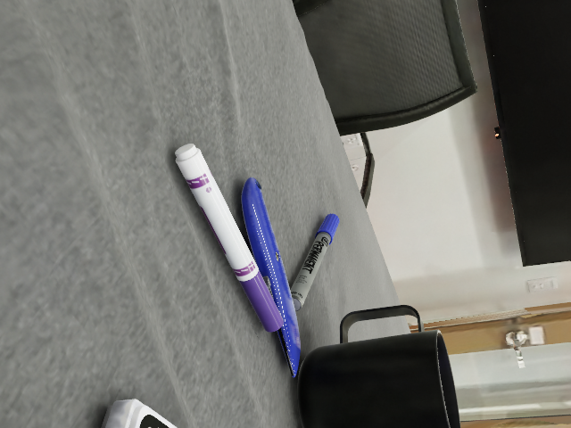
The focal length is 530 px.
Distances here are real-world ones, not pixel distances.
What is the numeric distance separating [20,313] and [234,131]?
0.220 m

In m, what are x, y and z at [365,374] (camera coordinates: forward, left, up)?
(0.360, -0.055, -0.110)

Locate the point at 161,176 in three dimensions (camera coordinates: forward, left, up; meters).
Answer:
(0.274, 0.065, 0.019)

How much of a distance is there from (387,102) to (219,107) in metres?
1.081

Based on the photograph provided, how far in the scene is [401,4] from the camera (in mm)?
1233

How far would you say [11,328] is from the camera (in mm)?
176

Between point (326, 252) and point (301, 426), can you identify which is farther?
point (326, 252)

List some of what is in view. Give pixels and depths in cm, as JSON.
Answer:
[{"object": "black cup", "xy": [326, 382], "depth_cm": 36.9}, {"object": "white marker", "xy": [226, 234], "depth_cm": 30.9}, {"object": "blue capped marker", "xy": [306, 271], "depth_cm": 42.9}, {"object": "blue utility knife", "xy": [289, 333], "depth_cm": 36.6}]

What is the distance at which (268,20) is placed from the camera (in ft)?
1.652

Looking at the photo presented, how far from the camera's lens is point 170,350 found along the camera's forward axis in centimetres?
25.6

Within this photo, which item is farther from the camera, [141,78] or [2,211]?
[141,78]

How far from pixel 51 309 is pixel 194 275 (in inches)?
3.88

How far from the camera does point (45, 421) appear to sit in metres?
0.181

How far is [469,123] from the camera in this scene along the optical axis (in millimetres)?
1913

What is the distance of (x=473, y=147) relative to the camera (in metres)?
1.967

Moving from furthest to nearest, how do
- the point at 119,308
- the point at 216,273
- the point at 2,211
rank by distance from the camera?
the point at 216,273 > the point at 119,308 > the point at 2,211

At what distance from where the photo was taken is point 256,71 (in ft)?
1.461

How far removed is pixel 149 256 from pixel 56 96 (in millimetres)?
85
